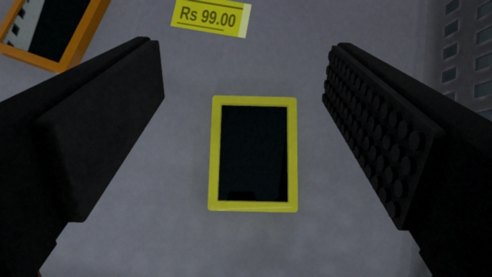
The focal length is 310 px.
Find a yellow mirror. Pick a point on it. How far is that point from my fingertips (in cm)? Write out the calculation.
Where the fingertips would meet: at (243, 68), depth ≈ 10.9 cm
Yellow mirror: at (270, 154), depth ≈ 14.1 cm
Forward = object depth - fingertip depth = 14.1 - 10.9 = 3.2 cm
Right of the fingertips ≈ 1.2 cm
Down from the fingertips ≈ 3.2 cm
Straight-line distance = √(forward² + right² + down²) = √(3.2² + 1.2² + 3.2²) = 4.7 cm
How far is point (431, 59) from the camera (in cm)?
15.3
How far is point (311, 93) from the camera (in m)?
0.155
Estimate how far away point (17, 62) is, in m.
0.156
